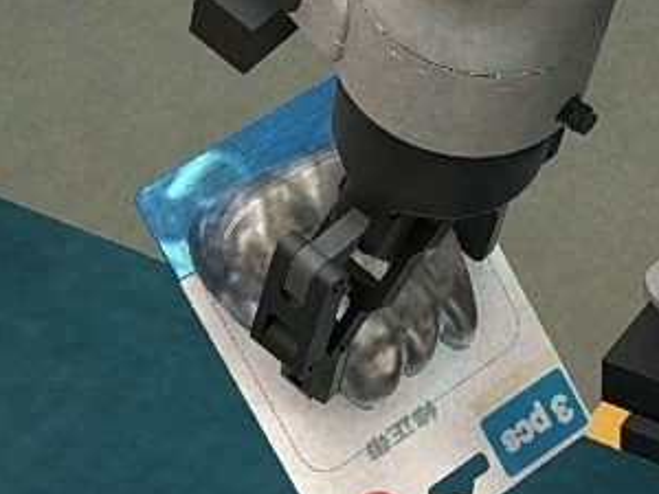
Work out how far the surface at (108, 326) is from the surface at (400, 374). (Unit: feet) 1.3 feet
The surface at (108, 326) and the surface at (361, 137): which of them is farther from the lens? The surface at (108, 326)
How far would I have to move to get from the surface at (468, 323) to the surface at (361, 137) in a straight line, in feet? 0.5 feet
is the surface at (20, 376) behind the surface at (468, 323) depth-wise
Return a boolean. True
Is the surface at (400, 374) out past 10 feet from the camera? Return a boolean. False
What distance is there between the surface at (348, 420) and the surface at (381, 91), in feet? 0.7 feet
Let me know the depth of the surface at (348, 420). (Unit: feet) 4.8 feet
